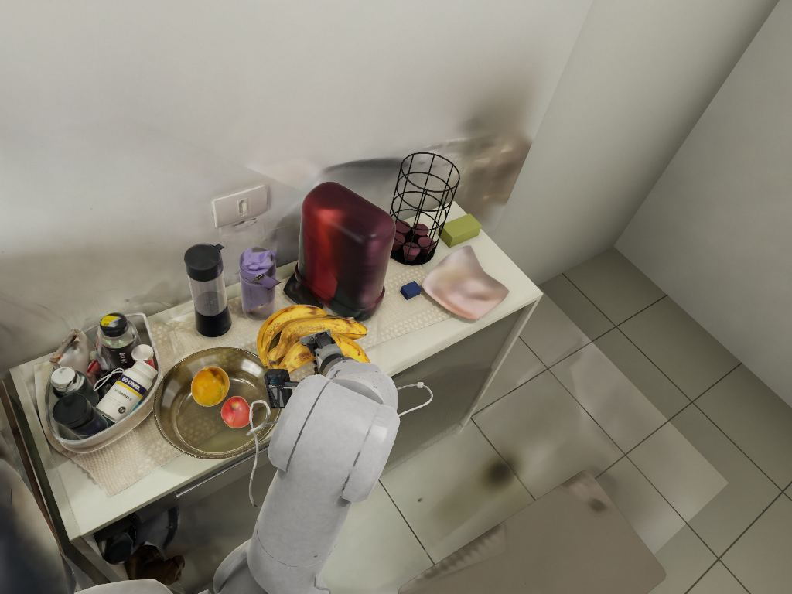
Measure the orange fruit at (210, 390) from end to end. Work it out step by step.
Physical size ≈ 8.0 cm
Endpoints: (210, 366), (210, 406)
Apparent size = 406 - 366 = 40 px
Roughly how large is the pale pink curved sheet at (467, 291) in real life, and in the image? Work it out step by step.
Physical size ≈ 19.0 cm
Endpoints: (441, 260), (486, 313)
Apparent size = √((486 - 441)² + (313 - 260)²) = 70 px
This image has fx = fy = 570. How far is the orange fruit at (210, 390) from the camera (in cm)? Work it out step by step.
Depth = focal length × physical size / apparent size = 570 × 8.0 / 40 = 114.0 cm
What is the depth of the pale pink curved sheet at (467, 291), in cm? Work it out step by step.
Depth = focal length × physical size / apparent size = 570 × 19.0 / 70 = 154.7 cm
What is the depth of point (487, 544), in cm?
202.1
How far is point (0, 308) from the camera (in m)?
1.076
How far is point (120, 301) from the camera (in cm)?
124.3
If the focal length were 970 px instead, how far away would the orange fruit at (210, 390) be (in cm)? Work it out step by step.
Depth = focal length × physical size / apparent size = 970 × 8.0 / 40 = 194.0 cm
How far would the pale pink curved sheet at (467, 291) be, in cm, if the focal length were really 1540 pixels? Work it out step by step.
Depth = focal length × physical size / apparent size = 1540 × 19.0 / 70 = 418.0 cm
